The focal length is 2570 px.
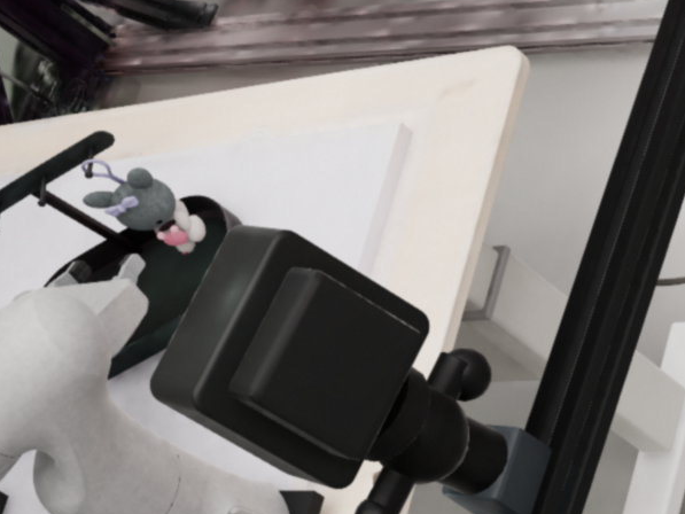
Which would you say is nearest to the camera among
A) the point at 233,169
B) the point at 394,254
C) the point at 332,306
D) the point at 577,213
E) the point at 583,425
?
the point at 332,306

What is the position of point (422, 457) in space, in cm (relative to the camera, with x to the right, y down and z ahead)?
(5.1, 12.8, 164.7)

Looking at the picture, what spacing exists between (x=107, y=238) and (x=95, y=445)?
1.760 ft

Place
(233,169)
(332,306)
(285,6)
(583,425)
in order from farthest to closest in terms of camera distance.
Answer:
1. (285,6)
2. (233,169)
3. (583,425)
4. (332,306)

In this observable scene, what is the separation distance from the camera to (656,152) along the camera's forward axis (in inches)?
70.76

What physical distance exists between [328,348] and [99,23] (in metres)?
2.607

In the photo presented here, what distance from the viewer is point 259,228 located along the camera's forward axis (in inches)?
63.30

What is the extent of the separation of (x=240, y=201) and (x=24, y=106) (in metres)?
1.508

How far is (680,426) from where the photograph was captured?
2.896 m

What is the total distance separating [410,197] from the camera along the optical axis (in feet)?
8.354

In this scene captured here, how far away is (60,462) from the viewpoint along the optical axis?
2.217 metres

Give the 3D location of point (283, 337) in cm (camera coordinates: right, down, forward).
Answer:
(-3.5, 4.9, 154.4)

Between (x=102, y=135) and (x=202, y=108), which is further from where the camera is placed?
(x=202, y=108)

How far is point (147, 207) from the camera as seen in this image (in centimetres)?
257.3

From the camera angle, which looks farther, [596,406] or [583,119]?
[583,119]

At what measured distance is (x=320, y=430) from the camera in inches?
61.34

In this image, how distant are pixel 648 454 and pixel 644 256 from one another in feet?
3.736

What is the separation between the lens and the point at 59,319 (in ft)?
7.042

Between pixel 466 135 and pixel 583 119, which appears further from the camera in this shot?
pixel 583 119

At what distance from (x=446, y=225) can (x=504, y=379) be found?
45.8 centimetres

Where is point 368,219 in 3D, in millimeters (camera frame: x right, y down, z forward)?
(26, -37, 2538)

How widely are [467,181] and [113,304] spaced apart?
1.194ft

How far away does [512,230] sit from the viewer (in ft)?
10.984
